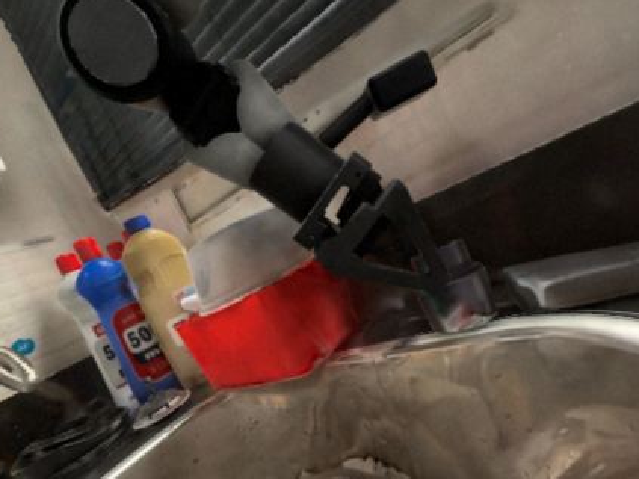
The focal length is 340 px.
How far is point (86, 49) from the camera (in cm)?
19.0
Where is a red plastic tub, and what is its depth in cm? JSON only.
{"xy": [268, 342], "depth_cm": 30.4}
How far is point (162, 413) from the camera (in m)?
0.380
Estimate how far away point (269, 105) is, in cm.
22.2
